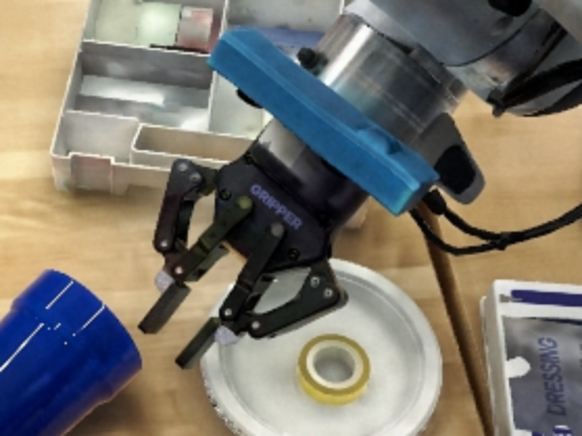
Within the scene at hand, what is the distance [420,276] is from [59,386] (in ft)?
0.93

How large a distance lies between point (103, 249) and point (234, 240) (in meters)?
0.15

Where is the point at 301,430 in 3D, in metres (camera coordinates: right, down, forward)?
(0.006, 0.133, 0.776)

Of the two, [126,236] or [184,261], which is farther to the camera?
[126,236]

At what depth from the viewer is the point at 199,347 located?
737 mm

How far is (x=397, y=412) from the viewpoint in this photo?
2.585 feet

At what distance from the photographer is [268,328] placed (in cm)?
72.5

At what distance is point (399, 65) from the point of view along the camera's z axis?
69.3cm

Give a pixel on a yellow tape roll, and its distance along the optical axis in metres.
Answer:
[328,343], 0.801 metres

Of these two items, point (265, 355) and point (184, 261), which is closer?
point (184, 261)

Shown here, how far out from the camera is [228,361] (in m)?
0.79

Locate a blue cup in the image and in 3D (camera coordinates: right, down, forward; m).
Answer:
(74, 347), at (-0.127, 0.076, 0.716)

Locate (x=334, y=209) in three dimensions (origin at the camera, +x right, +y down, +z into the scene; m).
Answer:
(0.025, -0.005, 0.716)

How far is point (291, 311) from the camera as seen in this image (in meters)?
0.72

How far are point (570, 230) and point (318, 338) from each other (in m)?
0.23

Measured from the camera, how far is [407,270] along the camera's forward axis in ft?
2.87

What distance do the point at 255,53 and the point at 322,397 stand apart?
24.1 centimetres

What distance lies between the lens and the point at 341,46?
70.6 cm

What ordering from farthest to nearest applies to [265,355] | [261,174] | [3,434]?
[265,355] > [261,174] > [3,434]
